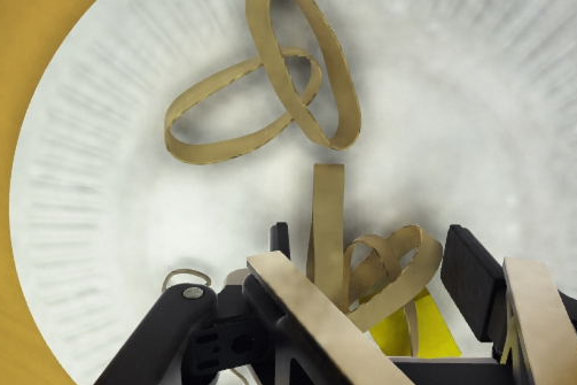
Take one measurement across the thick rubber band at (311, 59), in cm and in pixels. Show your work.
True span ≈ 2.3 cm
Edge pixels: (269, 78), (341, 47)
Span in pixels = √((341 - 269)² + (78 - 47)²) = 78 px
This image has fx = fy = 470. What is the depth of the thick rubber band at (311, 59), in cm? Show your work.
Distance = focal length × true span / span in pixels = 470 × 2.3 / 78 = 13.9 cm
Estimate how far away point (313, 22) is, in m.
0.138
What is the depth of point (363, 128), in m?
0.163
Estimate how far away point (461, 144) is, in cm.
16.6
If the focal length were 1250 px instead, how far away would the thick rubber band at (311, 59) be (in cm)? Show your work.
Distance = focal length × true span / span in pixels = 1250 × 2.3 / 78 = 36.9 cm
